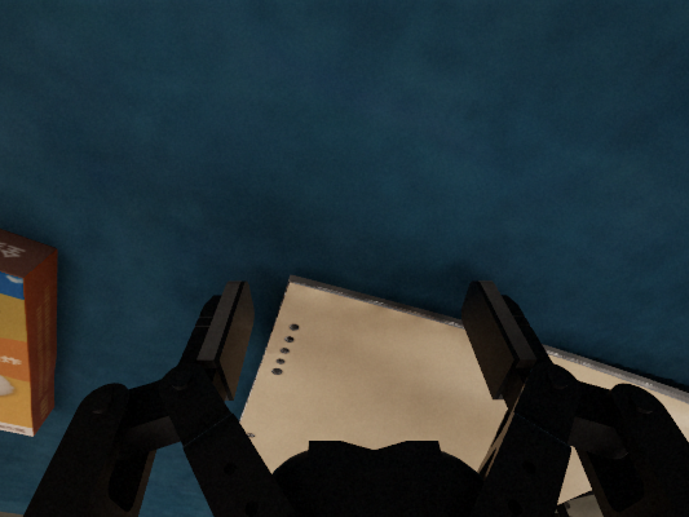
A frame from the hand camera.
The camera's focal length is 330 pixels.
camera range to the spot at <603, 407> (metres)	0.091
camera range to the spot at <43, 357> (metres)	0.168
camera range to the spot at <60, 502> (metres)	0.066
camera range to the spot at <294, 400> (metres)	0.201
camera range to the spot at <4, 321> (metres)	0.137
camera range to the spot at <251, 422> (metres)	0.218
